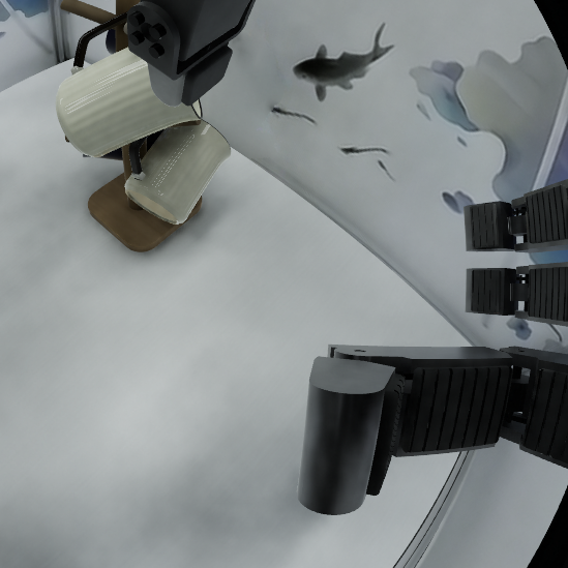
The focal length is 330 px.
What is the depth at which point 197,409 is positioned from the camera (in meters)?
0.298

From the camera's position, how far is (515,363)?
7.3 cm

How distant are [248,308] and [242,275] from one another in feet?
0.143

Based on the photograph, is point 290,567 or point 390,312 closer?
point 290,567

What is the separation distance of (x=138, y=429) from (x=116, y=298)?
0.146 meters

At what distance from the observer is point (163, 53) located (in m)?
0.062

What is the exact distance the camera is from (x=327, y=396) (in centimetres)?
4.6

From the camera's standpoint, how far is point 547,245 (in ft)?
0.338

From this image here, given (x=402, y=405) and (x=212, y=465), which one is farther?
(x=212, y=465)

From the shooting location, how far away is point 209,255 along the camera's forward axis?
0.387 meters

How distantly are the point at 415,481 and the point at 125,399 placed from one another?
33.9 centimetres

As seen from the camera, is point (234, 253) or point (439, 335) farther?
point (439, 335)

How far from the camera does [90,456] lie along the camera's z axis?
0.793ft

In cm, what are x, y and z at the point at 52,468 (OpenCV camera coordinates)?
(-22.1, 18.0, 22.2)

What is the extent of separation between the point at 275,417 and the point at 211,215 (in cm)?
26.4

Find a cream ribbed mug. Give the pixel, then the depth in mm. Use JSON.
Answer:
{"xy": [123, 98], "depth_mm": 178}

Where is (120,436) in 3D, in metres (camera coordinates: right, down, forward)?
(-0.155, 0.147, 0.262)

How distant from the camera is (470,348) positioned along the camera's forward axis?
84mm
